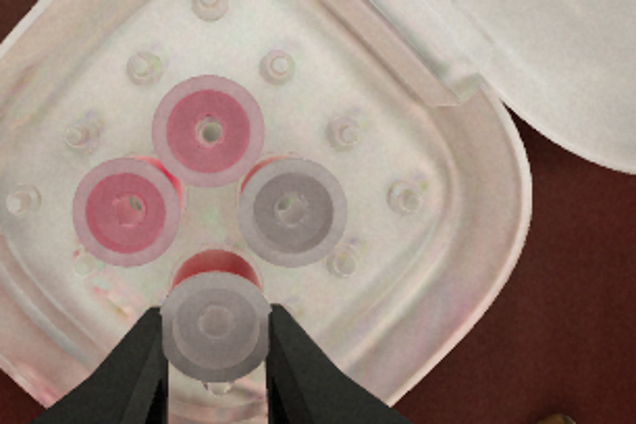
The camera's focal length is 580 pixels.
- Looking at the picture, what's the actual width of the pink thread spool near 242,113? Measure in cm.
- Maybe 2.2 centimetres.
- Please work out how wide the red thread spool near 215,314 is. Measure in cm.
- Roughly 2.1 centimetres.
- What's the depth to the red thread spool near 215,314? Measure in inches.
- It's 4.9 inches away.
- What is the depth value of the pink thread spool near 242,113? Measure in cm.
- 11.7 centimetres.
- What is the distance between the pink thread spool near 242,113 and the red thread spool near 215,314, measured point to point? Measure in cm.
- 4.4 centimetres
